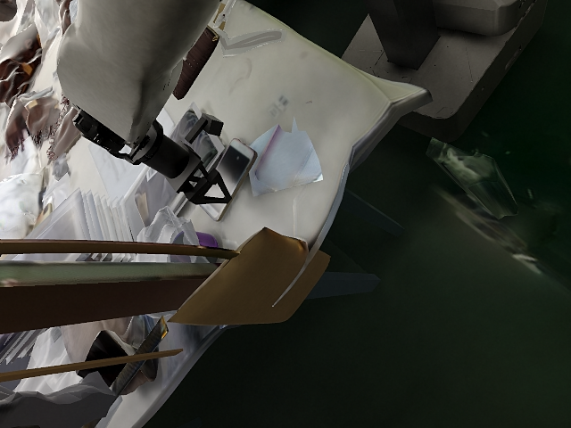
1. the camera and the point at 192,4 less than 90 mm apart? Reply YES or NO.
NO
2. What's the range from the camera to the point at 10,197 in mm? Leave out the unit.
1097
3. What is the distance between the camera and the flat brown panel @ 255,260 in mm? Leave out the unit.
375
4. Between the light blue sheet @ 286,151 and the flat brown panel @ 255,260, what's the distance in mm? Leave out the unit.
229
